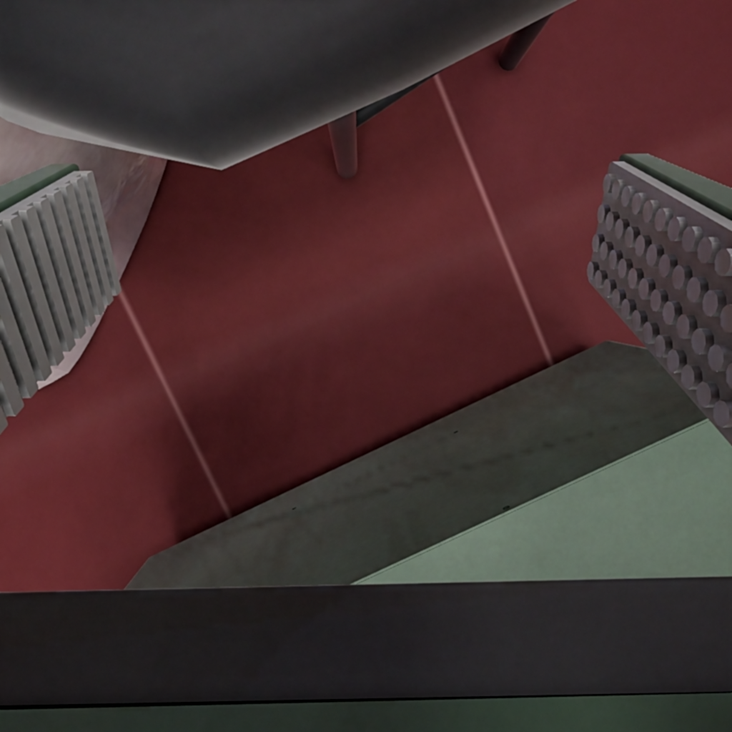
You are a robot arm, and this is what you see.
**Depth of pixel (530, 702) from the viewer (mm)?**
The camera is 21 millimeters from pixel (530, 702).

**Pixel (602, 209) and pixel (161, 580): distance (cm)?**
roughly 52.9 centimeters

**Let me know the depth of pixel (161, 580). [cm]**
Looks like 53.1 centimeters.

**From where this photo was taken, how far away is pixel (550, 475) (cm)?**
Somewhere near 36.9 centimeters.

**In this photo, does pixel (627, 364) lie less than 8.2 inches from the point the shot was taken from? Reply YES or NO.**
NO

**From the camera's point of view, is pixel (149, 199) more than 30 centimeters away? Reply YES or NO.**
YES

